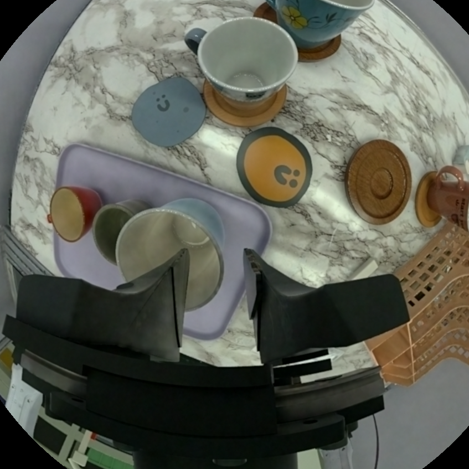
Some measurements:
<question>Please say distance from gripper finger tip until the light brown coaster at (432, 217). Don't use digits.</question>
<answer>Three hundred thirty-four millimetres.</answer>
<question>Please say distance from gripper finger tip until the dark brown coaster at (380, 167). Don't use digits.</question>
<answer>Two hundred nineteen millimetres.</answer>
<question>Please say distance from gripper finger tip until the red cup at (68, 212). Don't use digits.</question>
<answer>Two hundred twenty-one millimetres.</answer>
